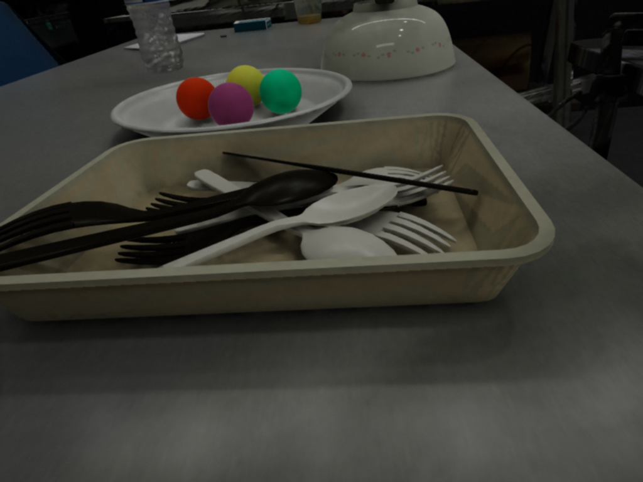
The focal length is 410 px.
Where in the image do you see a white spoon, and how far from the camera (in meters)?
[358,197], 0.211 meters

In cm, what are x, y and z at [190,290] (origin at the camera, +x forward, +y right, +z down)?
(15.6, -4.9, 1.9)

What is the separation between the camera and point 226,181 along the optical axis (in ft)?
0.790

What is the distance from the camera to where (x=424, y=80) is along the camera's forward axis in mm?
473

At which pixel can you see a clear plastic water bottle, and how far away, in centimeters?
[154, 42], 62.1 centimeters

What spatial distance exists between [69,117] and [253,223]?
399mm

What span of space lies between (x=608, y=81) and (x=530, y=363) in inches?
21.39

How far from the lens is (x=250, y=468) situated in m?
0.119

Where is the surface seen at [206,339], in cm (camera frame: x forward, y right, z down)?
(16.3, -4.5, 3.9)

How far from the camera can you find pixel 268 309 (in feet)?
0.549

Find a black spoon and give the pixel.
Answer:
(303, 180)

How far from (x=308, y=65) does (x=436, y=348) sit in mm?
547

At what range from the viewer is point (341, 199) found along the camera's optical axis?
212 mm

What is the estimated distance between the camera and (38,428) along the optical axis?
136 millimetres

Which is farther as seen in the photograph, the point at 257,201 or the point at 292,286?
the point at 257,201

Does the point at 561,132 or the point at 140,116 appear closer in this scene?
the point at 561,132

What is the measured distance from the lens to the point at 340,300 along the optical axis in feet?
0.529

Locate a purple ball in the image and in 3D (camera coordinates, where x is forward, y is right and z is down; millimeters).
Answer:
(226, 96), at (344, -79, -120)

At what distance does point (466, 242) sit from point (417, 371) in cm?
7.9

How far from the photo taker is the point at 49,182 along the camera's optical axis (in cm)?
31.6

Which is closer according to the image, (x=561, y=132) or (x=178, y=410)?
(x=178, y=410)
